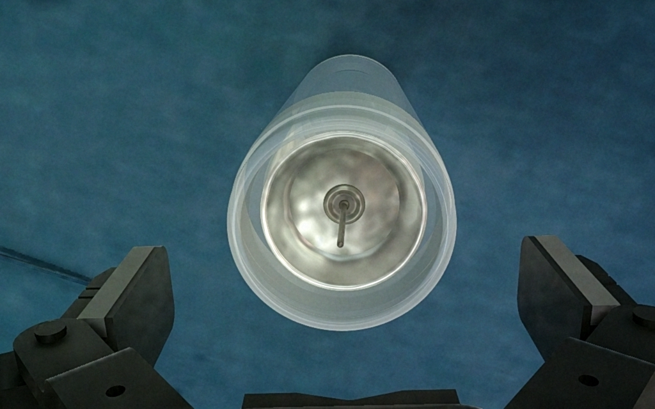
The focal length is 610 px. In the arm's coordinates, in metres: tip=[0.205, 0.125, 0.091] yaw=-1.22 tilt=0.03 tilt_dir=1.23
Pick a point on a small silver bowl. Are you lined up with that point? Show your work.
Small silver bowl: at (360, 183)
Where the gripper would land: (344, 225)
Offset right in the image ≈ 0.006 m
Offset up in the image ≈ 0.013 m
Image right, in the arm's axes = (cos(yaw), sin(yaw)) = (cos(-1.22), sin(-1.22)) = (0.344, -0.939)
Image up, in the arm's axes = (-sin(yaw), cos(yaw)) = (0.939, 0.344)
Move = offset right * image right + offset up * image up = 0.006 * (0.344, -0.939) + 0.013 * (0.939, 0.344) = (0.014, -0.001) m
Target = tip + move = (0.205, 0.125) + (0.014, -0.001) = (0.219, 0.124) m
Distance to move = sqrt(0.014^2 + (-0.001)^2) = 0.014 m
Lined up (within 0.02 m)? 0.014 < 0.02, so yes
